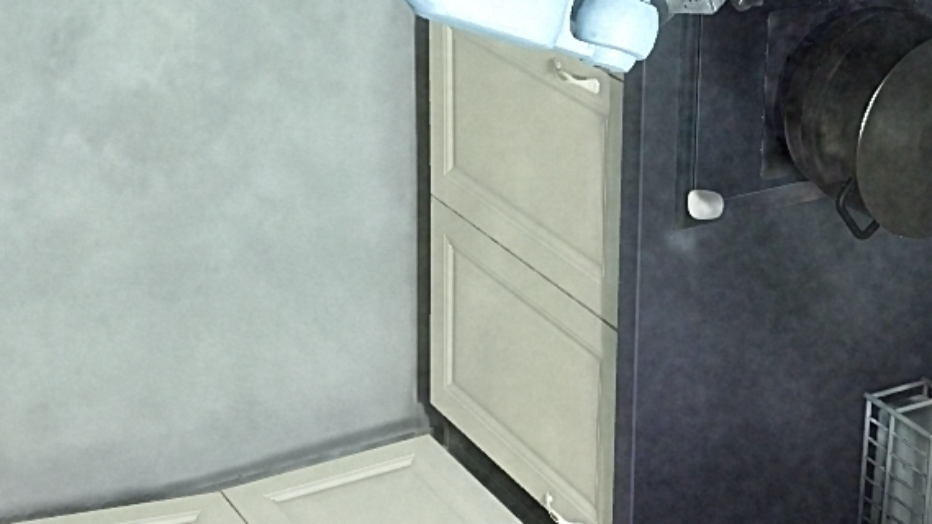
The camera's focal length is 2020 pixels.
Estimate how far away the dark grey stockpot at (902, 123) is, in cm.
257.8
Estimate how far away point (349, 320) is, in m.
3.33
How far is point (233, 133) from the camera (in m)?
3.12
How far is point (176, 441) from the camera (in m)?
3.23
